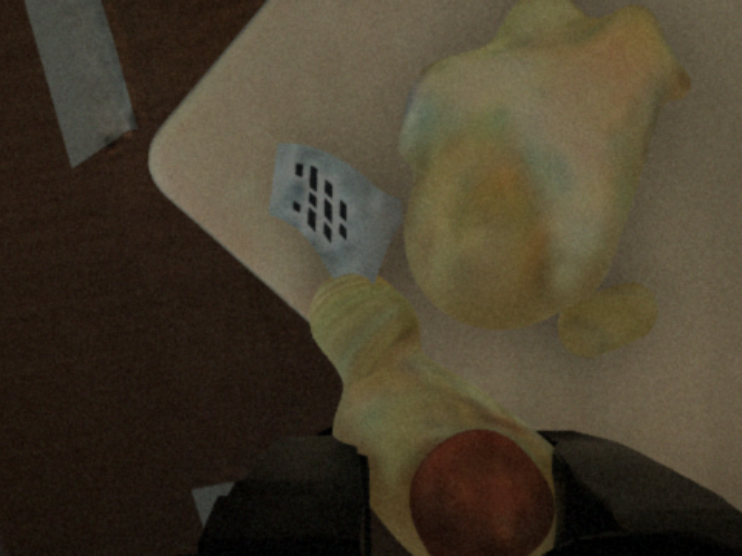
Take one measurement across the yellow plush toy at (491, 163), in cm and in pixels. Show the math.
Physical size: about 3.0 cm
Endpoints: (399, 150), (638, 185)
Apparent size = sqrt((638 - 399)^2 + (185 - 150)^2) = 242 px
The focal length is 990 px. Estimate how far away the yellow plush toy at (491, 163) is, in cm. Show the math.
Depth = focal length * physical size / apparent size = 990 * 3.0 / 242 = 12.3 cm
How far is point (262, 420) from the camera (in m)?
0.285
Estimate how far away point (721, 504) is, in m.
0.111
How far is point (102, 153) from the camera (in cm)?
27.2
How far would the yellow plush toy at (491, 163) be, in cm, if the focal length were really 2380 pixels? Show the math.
Depth = focal length * physical size / apparent size = 2380 * 3.0 / 242 = 29.5 cm
